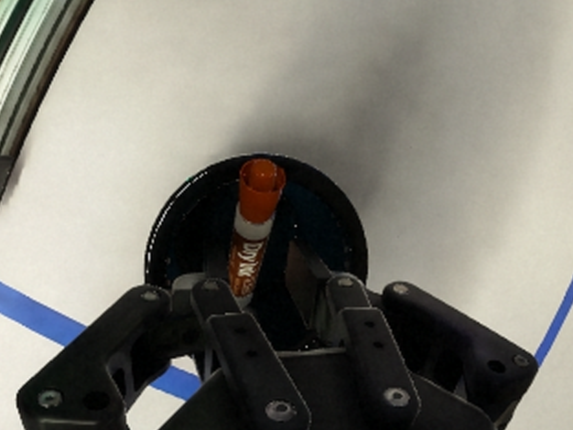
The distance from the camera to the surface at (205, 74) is 24.7 centimetres.
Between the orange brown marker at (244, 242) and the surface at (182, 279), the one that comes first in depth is the surface at (182, 279).
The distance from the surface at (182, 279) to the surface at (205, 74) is 16.0 centimetres.
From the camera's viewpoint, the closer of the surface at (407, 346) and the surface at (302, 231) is the surface at (407, 346).
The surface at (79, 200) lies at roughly 23.7 centimetres from the camera.
